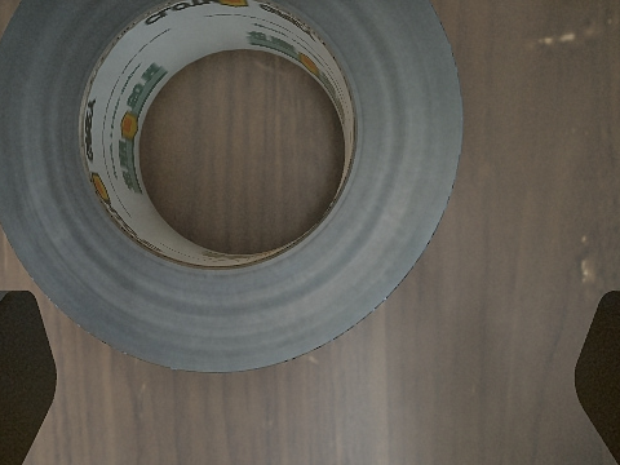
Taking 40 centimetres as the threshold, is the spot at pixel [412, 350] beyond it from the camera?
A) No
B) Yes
A)
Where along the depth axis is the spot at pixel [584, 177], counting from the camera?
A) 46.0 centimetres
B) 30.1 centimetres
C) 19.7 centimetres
C)
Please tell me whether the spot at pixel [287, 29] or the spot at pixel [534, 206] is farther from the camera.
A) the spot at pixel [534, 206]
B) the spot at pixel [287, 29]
A)
